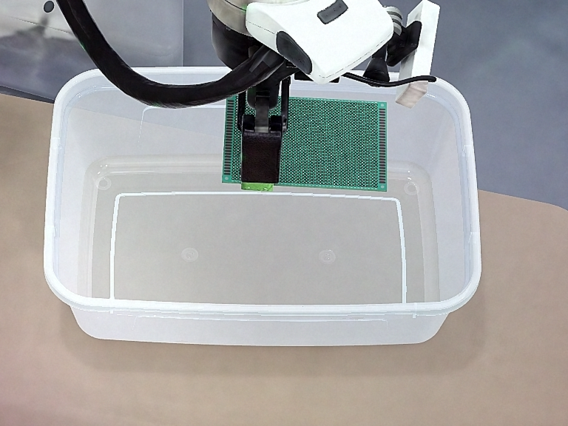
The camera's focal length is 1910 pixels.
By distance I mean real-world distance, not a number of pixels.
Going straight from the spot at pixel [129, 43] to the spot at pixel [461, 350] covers 1.12 m.
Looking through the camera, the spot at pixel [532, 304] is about 1.55 m away.
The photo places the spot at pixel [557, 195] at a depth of 2.66 m.
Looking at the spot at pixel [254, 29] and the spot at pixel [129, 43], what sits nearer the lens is the spot at pixel [254, 29].
